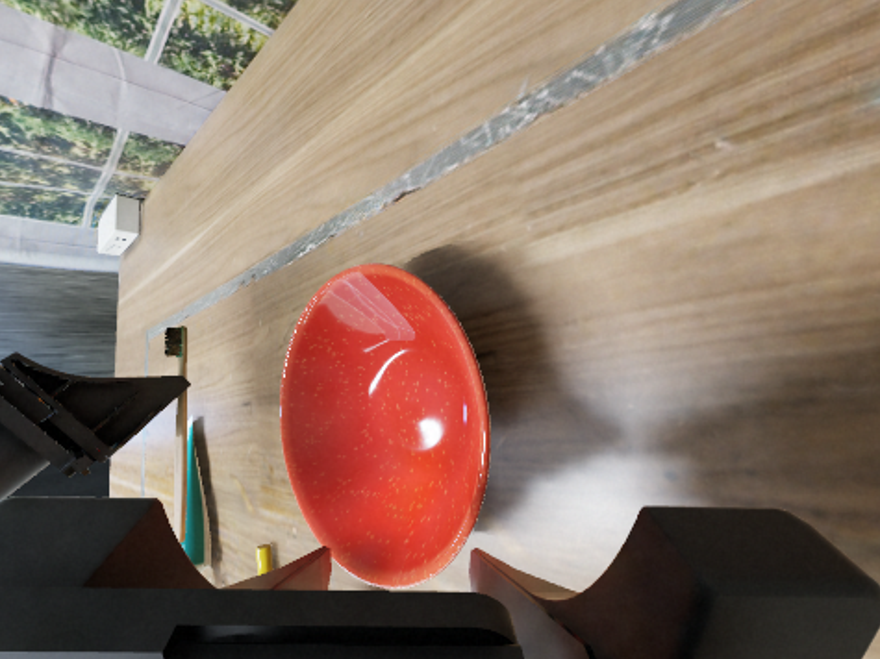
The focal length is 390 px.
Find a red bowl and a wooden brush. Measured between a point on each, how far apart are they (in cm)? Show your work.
Red bowl: at (343, 395), depth: about 27.5 cm
Wooden brush: at (182, 398), depth: about 36.0 cm
Offset in the image plane: about 16.5 cm
Depth offset = 36.0 - 27.5 = 8.5 cm
Distance = sqrt(offset in the image plane^2 + depth offset^2) = sqrt(16.5^2 + 8.5^2) = 18.6 cm
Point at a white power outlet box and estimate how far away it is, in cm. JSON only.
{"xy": [126, 224], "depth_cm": 74.0}
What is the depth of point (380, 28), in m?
0.31
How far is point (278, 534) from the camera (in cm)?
35.4
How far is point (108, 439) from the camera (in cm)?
31.5
